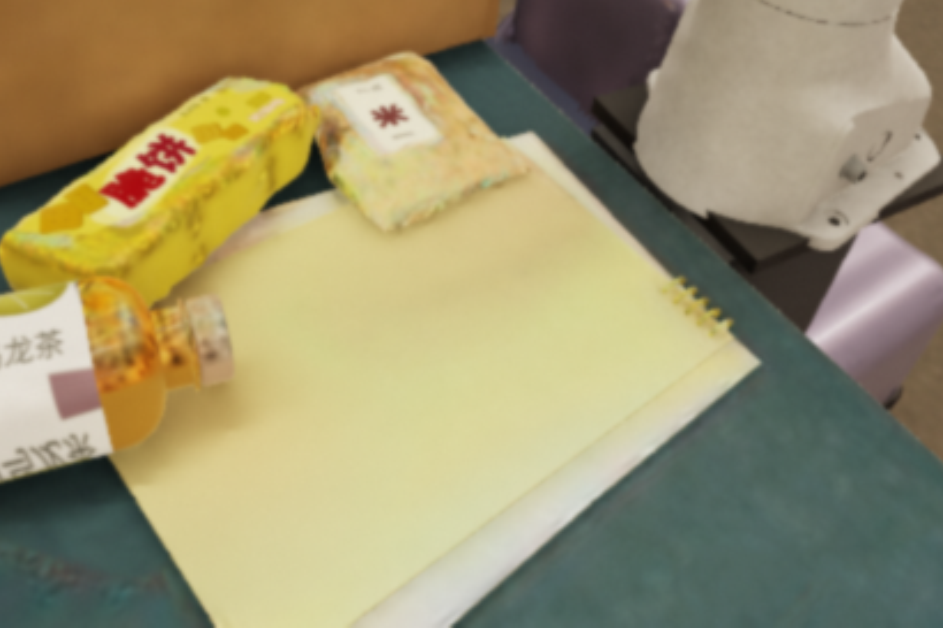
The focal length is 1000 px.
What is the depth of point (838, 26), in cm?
53.6
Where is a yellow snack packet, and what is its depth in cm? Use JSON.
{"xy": [127, 221], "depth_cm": 46.8}
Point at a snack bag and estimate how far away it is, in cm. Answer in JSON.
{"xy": [376, 148], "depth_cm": 58.0}
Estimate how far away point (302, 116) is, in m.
0.56
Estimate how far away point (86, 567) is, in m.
0.40
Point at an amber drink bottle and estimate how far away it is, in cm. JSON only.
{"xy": [113, 357], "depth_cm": 40.2}
